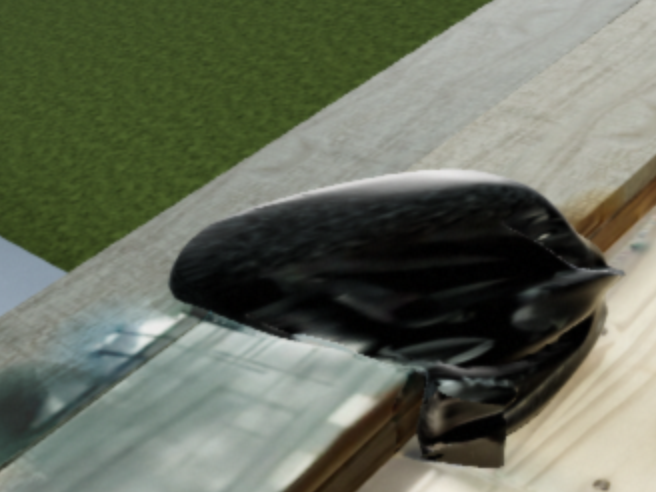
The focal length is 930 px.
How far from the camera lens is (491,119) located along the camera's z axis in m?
0.751

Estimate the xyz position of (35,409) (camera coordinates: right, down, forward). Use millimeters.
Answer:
(-175, 97, 536)

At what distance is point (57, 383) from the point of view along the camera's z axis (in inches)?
21.82

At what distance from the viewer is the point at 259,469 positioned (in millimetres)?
473

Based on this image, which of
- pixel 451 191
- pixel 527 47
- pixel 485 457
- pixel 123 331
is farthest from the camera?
pixel 527 47

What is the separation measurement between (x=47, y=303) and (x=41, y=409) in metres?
0.112

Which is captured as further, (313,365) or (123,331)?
(123,331)

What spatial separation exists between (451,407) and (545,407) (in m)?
0.073

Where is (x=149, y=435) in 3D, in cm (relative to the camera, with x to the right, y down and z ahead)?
(-9.9, 10.5, 50.5)

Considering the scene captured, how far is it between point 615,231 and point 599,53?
22.1 centimetres

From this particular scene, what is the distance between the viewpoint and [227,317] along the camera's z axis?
0.583 m

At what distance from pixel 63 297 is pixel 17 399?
10.3 cm

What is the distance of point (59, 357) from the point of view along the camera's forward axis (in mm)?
576

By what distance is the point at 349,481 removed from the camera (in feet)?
1.626

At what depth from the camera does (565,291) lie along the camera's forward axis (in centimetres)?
50.6

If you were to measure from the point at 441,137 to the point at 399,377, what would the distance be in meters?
0.274

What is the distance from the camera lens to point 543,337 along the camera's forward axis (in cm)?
51.2

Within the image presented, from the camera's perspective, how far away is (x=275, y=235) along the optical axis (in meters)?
0.579

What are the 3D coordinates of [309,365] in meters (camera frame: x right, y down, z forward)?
(-0.011, 0.069, 0.537)

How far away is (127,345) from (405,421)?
7.13 inches

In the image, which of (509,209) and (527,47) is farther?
(527,47)

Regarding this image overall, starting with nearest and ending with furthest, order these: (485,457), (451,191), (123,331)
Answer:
(485,457) < (451,191) < (123,331)

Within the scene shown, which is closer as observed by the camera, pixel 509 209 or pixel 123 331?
pixel 509 209
